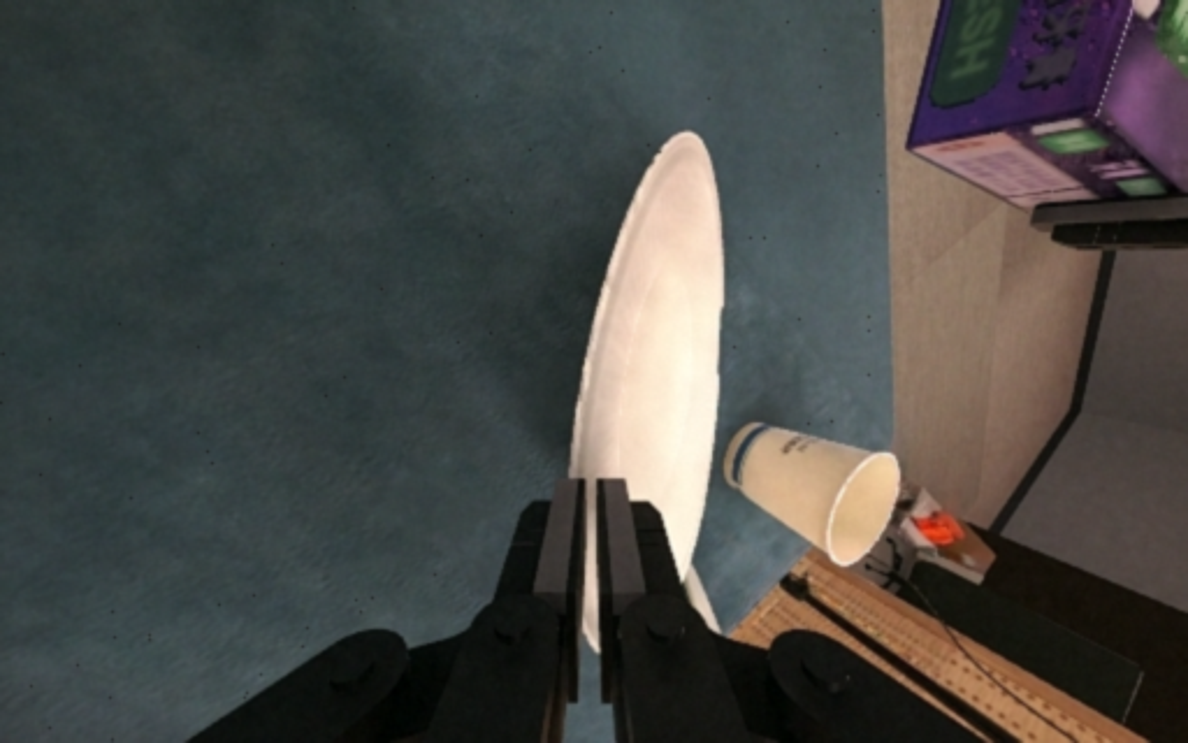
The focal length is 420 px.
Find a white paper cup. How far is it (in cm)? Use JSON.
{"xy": [820, 486], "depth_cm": 23.6}
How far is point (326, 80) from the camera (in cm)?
14.0
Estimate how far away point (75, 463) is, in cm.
12.9
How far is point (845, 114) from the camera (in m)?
0.286
